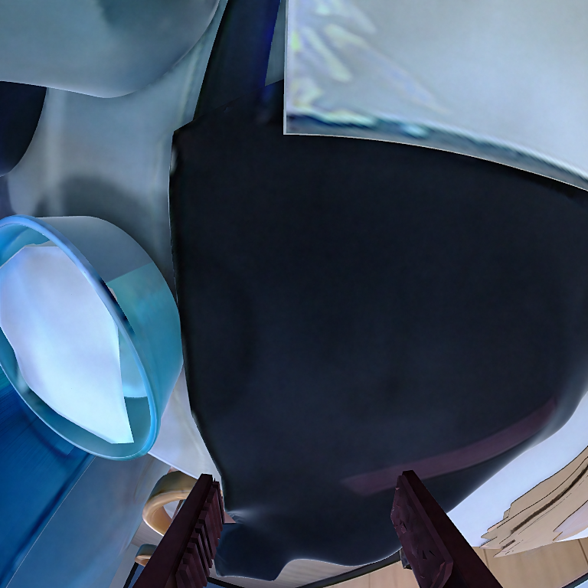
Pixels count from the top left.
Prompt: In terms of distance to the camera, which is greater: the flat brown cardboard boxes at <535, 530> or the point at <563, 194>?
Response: The flat brown cardboard boxes at <535, 530>.

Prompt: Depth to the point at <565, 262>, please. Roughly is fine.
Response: 0.11 m.

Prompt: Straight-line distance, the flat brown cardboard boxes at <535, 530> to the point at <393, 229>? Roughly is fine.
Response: 0.45 m.

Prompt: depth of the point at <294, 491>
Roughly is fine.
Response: 0.17 m.

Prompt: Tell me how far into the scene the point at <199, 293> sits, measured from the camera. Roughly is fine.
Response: 0.14 m.

